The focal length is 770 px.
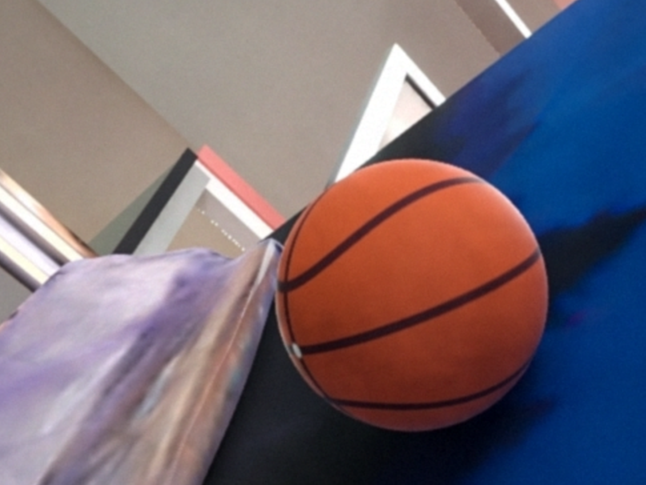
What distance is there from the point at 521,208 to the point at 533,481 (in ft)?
0.337

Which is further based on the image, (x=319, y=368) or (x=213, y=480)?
(x=213, y=480)

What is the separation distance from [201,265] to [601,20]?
206 millimetres

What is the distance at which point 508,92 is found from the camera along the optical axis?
0.309m

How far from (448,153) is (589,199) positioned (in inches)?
4.24

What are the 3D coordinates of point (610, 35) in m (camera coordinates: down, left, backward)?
(-0.074, -0.103, -0.274)

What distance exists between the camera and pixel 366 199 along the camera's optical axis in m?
0.155

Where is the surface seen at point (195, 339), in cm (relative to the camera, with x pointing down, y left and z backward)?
(4.0, 5.3, -31.9)

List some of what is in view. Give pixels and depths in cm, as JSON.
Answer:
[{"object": "orange basketball", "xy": [389, 323], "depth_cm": 14.5}]

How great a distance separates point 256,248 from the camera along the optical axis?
1.178ft

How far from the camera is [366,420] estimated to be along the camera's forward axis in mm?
163

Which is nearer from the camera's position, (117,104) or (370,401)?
(370,401)

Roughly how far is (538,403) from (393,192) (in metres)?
0.057

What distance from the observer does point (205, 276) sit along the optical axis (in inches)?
14.37

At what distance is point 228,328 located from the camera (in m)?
0.300

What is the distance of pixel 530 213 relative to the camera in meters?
0.226

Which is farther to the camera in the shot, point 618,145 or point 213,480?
point 213,480

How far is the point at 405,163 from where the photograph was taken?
0.165 m
